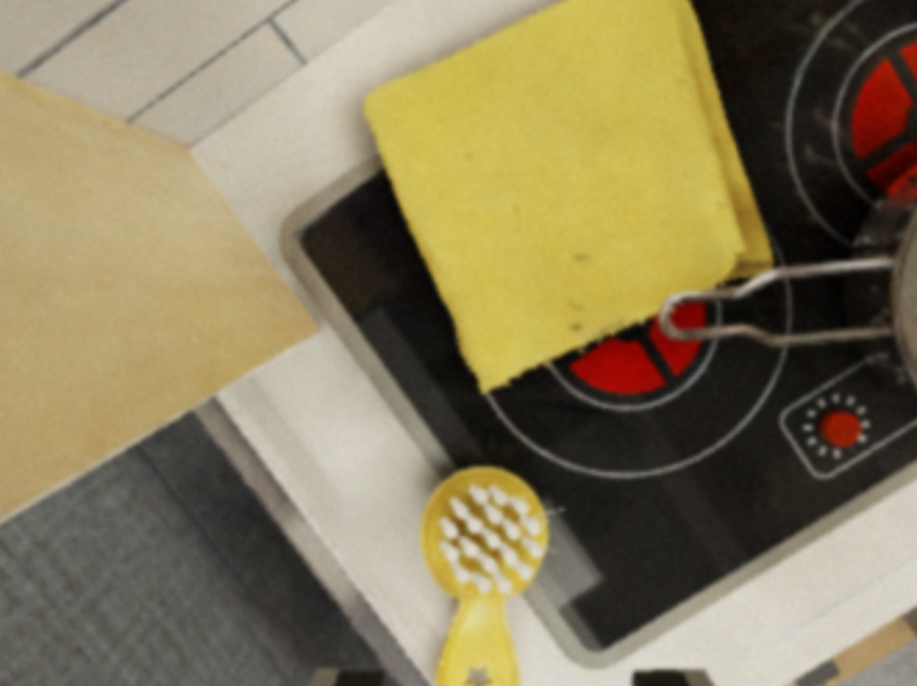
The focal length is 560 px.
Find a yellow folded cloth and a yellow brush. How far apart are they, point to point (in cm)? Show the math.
Yellow folded cloth: pixel (646, 181), depth ≈ 17.4 cm
Yellow brush: pixel (473, 562), depth ≈ 17.8 cm
Difference across the image ≈ 13.2 cm
Depth difference = 17.8 − 17.4 = 0.4 cm
Straight-line distance = √(difference across the image² + depth difference²) = √(13.2² + 0.4²) = 13.2 cm
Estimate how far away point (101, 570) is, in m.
0.210
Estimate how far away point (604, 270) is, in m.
0.178
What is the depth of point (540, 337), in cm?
18.0
